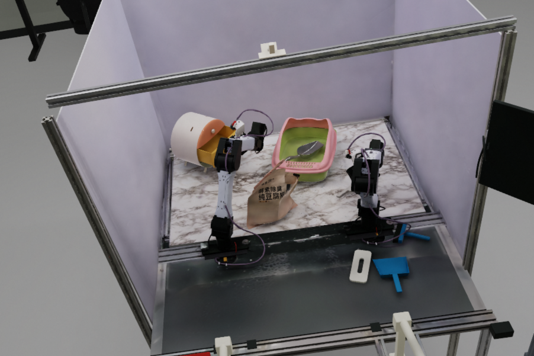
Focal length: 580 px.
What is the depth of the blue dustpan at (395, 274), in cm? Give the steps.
Actual span ≈ 10.6 cm
Edges: (380, 276), (408, 274)
Span in the image = √((408 − 380)² + (276 − 274)²) = 28 px
Depth = focal length × actual span ÷ span in the image = 580 × 10.6 ÷ 28 = 219.6 cm
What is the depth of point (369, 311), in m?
2.114
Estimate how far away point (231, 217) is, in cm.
238.8
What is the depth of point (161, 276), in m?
2.385
